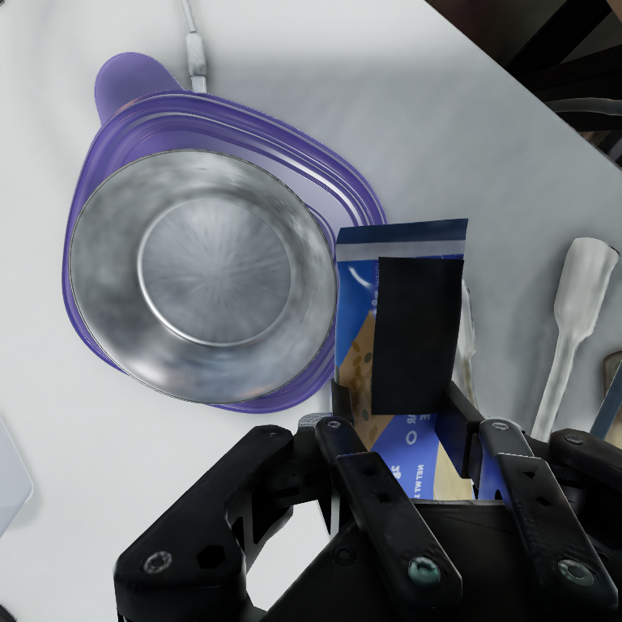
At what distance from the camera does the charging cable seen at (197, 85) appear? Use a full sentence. The charging cable seen at (197, 85) sits 7.4 in from the camera.
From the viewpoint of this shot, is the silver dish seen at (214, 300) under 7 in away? nope
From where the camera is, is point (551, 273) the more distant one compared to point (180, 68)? yep
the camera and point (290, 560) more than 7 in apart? yep
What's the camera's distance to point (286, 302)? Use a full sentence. Looking through the camera, point (286, 302) is about 9.0 in away.
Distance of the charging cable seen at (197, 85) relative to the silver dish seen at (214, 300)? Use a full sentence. The distance separating the silver dish seen at (214, 300) and the charging cable seen at (197, 85) is roughly 4.3 in.
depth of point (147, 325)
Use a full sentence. The distance between the lens and point (147, 325) is 9.0 in.
